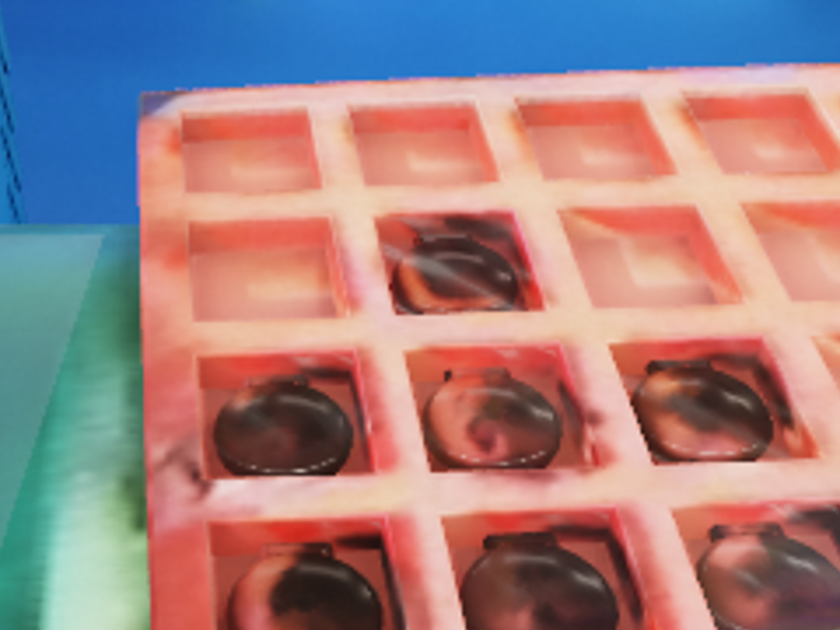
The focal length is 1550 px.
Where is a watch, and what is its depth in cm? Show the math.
Position in the image: (551, 614)
Edge pixels: (459, 593), (629, 583)
Size in pixels = √((629 − 459)² + (593 − 583)²) = 170 px
True size ≈ 4.9 cm
Depth = focal length × true size / size in pixels = 1550 × 4.9 / 170 = 44.7 cm
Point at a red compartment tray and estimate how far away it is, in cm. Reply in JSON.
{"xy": [726, 204], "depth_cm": 56.4}
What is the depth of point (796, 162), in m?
0.609
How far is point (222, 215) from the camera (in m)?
0.563
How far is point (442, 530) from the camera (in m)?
0.449
